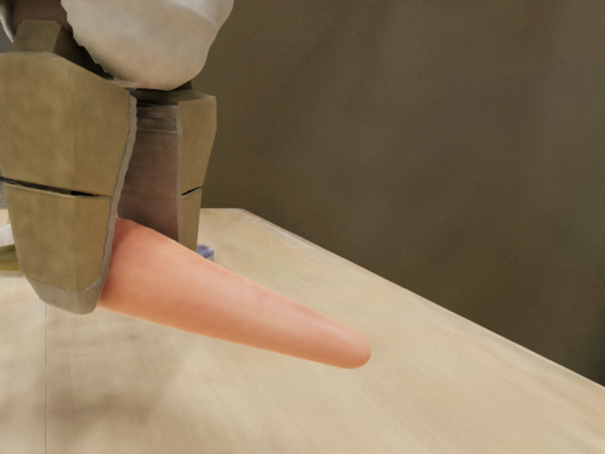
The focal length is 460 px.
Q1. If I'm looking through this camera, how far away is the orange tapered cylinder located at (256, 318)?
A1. Approx. 16.7 cm

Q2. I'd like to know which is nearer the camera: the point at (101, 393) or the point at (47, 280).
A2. The point at (47, 280)

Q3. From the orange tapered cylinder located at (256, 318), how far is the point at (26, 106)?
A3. Approx. 10.6 cm

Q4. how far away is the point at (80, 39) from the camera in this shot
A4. Approx. 15.4 cm

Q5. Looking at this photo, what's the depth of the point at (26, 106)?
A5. Approx. 15.4 cm

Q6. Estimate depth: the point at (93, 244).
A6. Approx. 16.9 cm

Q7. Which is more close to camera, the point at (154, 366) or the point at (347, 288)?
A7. The point at (154, 366)

